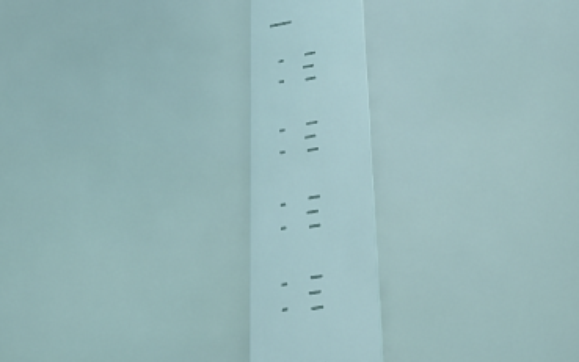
Relative to the camera, is pixel 515,231 farther off than pixel 21,275? Return JSON.

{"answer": false}

Distance of pixel 468,267 from the lens (cm)? A rough figure will do. Return JSON.

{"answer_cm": 49}

In the actual world, pixel 515,231 is how far from pixel 287,251 (cm)? A rough figure will do. Return JSON.

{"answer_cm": 11}

